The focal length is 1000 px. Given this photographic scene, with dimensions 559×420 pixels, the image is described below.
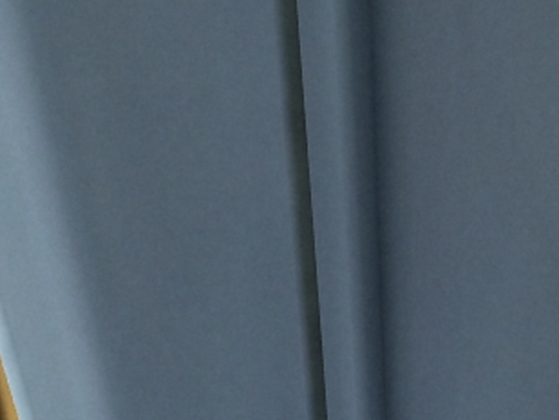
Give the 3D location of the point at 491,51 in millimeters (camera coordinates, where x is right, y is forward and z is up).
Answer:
(9, 41, 6)

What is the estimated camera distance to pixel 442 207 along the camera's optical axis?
45mm

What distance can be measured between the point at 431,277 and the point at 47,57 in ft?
0.065

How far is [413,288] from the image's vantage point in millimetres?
47

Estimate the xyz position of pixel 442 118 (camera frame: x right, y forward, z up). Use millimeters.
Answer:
(7, 43, 4)

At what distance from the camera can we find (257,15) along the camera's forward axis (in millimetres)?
40

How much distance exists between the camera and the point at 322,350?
49 mm

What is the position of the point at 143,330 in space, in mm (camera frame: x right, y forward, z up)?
(-6, 48, -6)

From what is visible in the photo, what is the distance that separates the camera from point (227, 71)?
0.041 m

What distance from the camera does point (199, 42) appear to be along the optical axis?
41mm

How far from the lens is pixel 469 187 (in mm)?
44

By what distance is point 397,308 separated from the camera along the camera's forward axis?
0.048 meters

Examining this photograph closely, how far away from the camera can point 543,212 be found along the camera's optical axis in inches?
1.77
